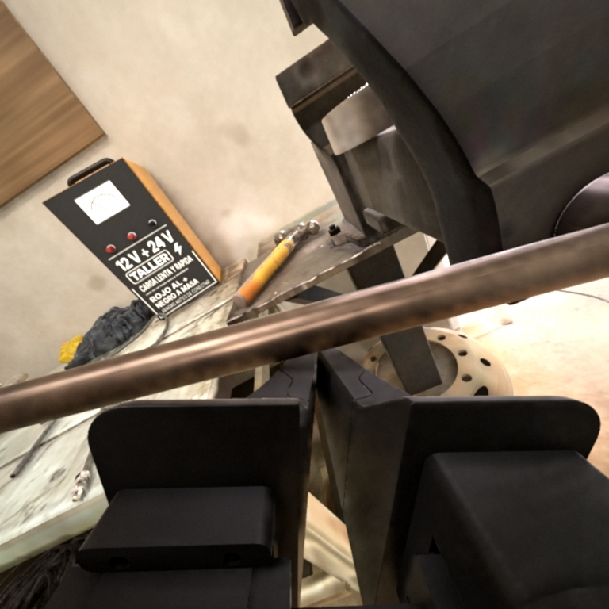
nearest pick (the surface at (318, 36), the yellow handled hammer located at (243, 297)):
the yellow handled hammer located at (243, 297)
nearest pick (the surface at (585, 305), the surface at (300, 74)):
the surface at (300, 74)
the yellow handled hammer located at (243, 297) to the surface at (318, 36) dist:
0.873 m
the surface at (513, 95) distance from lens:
0.074 m
